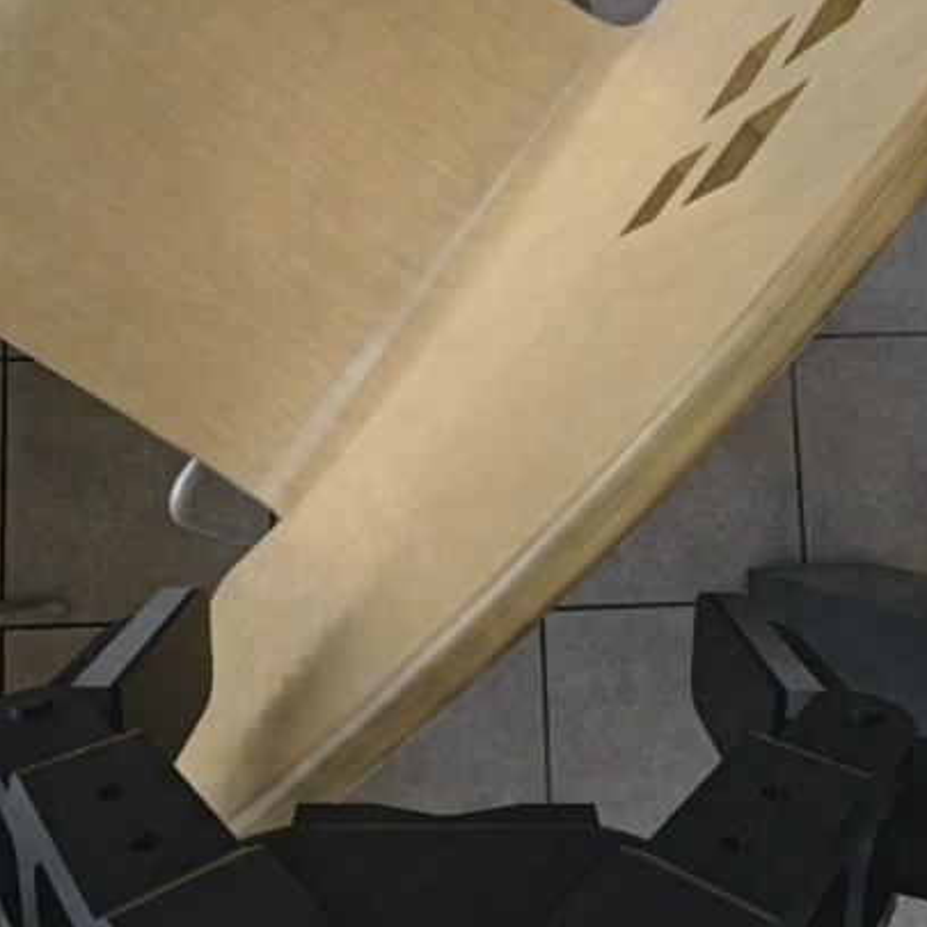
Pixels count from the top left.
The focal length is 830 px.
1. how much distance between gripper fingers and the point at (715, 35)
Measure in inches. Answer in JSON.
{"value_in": 8.5}
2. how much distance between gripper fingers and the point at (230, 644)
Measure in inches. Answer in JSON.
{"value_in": 3.8}
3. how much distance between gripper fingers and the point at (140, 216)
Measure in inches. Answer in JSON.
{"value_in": 17.2}
